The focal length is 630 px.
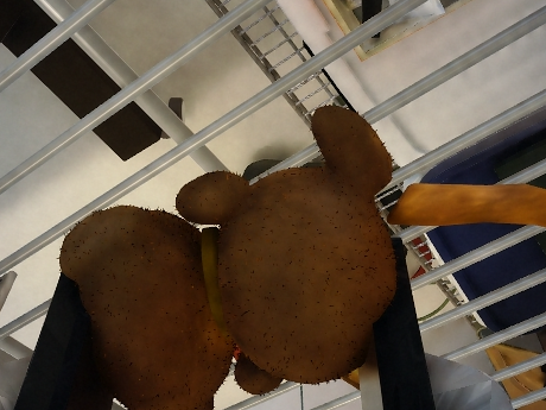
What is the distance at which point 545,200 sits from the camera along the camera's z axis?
0.11m

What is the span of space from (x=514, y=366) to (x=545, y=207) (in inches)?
5.25

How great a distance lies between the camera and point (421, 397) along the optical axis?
8.8 cm

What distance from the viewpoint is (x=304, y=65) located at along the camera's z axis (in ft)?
0.48

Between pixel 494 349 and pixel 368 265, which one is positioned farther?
pixel 494 349

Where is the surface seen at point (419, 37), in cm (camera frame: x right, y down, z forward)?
(13.8, -15.7, 59.6)

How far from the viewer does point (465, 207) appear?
107mm

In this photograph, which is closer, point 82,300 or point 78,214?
point 82,300

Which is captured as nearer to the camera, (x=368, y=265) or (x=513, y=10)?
(x=368, y=265)

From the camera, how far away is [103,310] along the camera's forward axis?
9.8 cm

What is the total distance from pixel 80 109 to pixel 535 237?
0.60 meters

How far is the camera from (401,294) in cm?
10.2

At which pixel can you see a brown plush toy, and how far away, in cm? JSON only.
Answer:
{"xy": [163, 352], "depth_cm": 9.8}

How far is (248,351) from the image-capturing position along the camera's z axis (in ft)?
0.33

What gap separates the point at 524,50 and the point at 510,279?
11.28 inches

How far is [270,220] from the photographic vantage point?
0.10 meters

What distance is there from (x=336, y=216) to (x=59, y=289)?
4.7 cm

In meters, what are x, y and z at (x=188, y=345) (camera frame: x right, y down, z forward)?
(-0.013, 0.022, 0.100)
